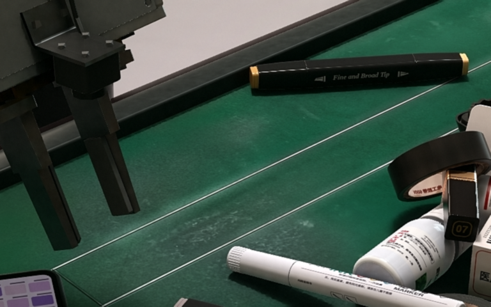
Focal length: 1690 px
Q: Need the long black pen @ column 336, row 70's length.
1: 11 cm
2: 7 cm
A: 2
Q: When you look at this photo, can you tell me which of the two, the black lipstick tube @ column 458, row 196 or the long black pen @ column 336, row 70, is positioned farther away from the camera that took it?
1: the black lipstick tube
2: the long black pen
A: 2
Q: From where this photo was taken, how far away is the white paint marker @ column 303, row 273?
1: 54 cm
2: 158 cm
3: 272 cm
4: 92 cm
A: 4
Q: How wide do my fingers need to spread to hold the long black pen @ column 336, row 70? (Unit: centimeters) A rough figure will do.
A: 2 cm
